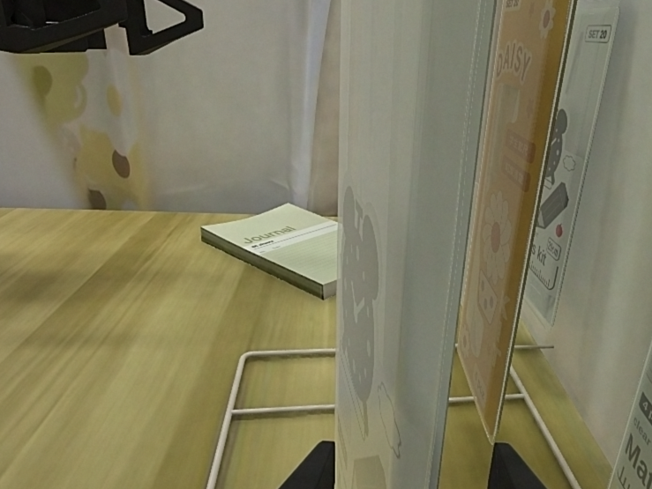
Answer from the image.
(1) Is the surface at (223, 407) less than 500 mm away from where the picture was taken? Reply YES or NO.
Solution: YES
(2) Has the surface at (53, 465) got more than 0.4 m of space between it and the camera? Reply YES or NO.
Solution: NO
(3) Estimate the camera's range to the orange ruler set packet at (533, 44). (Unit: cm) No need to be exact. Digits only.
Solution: 19
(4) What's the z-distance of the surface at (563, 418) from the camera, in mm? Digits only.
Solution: 331
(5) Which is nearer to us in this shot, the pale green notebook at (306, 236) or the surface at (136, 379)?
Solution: surface at (136, 379)
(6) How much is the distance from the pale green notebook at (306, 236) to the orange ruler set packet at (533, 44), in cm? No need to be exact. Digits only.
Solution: 43
